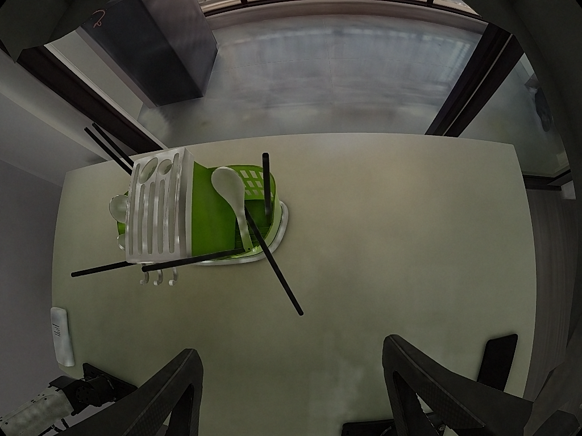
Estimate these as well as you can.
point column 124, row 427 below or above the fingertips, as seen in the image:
below
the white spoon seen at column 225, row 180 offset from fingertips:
left: 75 millimeters / up: 19 millimeters / forward: 255 millimeters
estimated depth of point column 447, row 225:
371 millimeters
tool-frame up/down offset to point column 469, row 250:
down: 94 millimeters
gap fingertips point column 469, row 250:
412 millimeters
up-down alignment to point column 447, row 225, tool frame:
down: 57 millimeters
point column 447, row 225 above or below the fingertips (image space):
above
